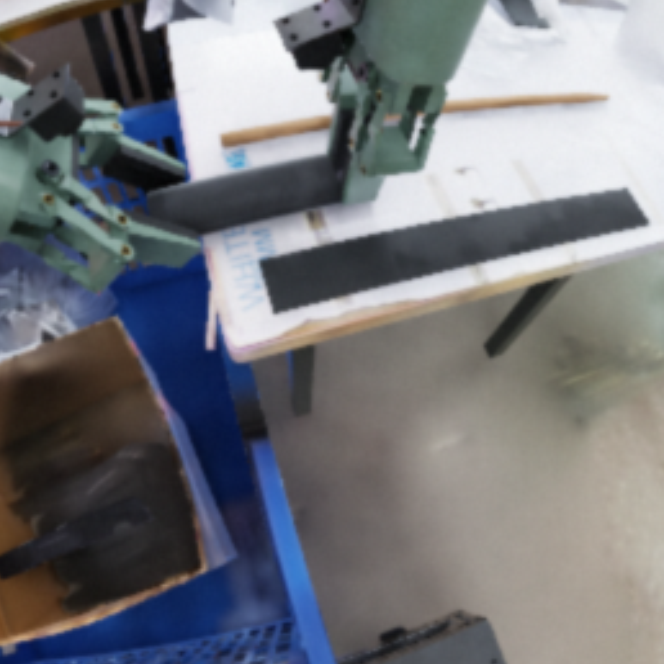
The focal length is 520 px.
From the lens, the black strip at <438, 248> is about thirty-one centimetres away.
The depth of the open cardboard box at <75, 397> minus the depth of point <281, 276> comes out to forty-two centimetres.
In the comparison between point <366, 21> and the short black sleeve at <261, 194>, the closer to the camera is point <366, 21>.
Comparing point <50, 328> and point <642, 214>, the smaller distance from the camera belongs to point <642, 214>.
The depth of point <16, 328> is eighty-nine centimetres.
The estimated distance from the black strip at <438, 248> to the open cardboard box at <75, 397> is sixty-three centimetres.
Out of point <99, 258> and point <438, 258>, the one further from the camera is point <438, 258>.
